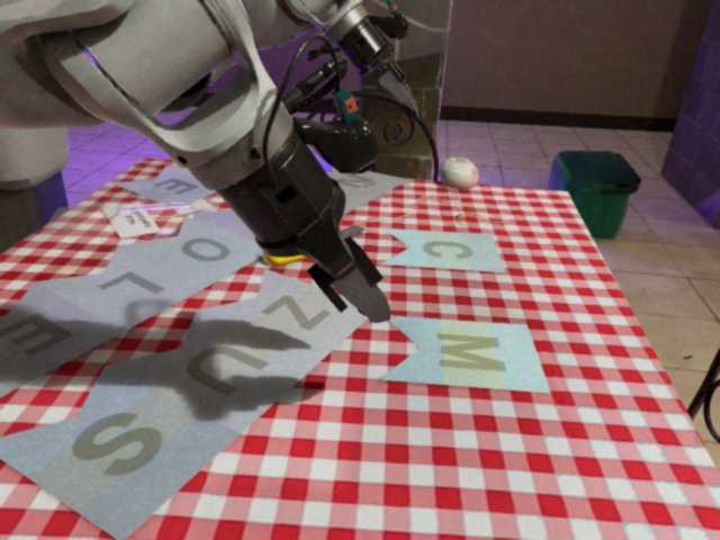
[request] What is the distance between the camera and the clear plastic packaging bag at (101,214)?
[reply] 82.6cm
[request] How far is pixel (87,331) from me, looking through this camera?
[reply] 57.8cm
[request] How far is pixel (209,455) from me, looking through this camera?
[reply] 44.4cm
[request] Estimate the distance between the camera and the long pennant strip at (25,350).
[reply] 54.7cm
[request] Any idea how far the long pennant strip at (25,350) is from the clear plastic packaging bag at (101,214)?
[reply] 32.3cm
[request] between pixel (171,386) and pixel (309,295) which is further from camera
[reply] pixel (309,295)
